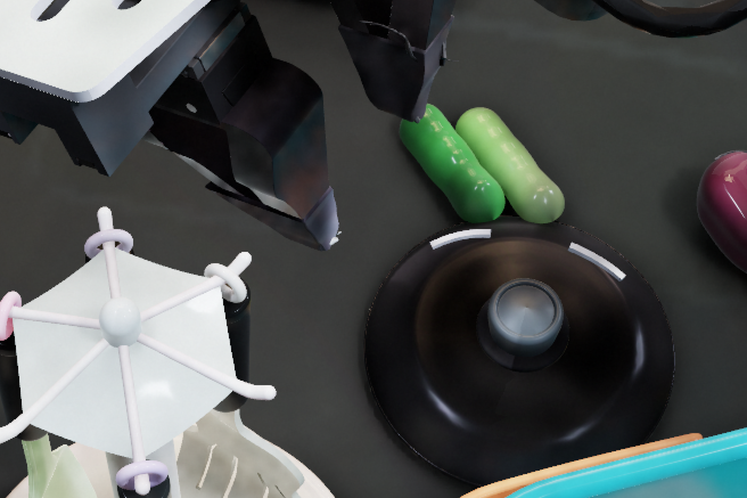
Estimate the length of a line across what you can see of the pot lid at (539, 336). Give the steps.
Actual size ≈ 11.2 cm
Opposite edges: (368, 382), (661, 304)
Size in pixels = √((661 − 368)² + (382 − 304)²) = 303 px
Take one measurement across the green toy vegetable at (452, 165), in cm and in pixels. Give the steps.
Actual size ≈ 1.9 cm
Opposite edges: (432, 181), (471, 151)
Size in pixels = √((471 − 432)² + (181 − 151)²) = 49 px
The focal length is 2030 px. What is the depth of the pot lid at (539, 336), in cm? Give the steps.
Distance from the camera = focal length × actual size / size in pixels = 2030 × 11.2 / 303 = 75.0 cm
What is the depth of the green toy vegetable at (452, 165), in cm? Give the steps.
Distance from the camera = focal length × actual size / size in pixels = 2030 × 1.9 / 49 = 78.7 cm
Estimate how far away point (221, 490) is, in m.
0.68
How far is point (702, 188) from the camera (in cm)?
75.7
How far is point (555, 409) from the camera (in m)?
0.71
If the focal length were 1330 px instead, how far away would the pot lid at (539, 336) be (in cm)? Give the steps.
Distance from the camera = focal length × actual size / size in pixels = 1330 × 11.2 / 303 = 49.2 cm
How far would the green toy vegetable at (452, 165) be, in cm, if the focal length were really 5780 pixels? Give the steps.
Distance from the camera = focal length × actual size / size in pixels = 5780 × 1.9 / 49 = 224.1 cm
